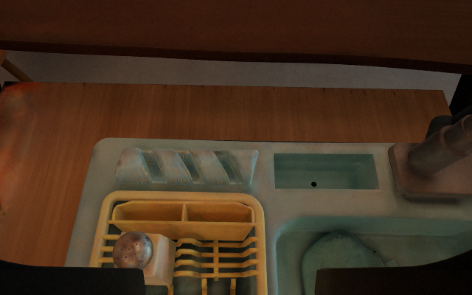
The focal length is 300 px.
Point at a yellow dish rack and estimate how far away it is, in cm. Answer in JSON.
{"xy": [196, 214], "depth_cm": 25.9}
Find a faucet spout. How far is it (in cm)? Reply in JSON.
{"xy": [453, 144], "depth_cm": 22.1}
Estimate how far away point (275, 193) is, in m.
0.257
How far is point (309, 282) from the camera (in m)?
0.272
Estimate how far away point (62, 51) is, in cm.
31.2
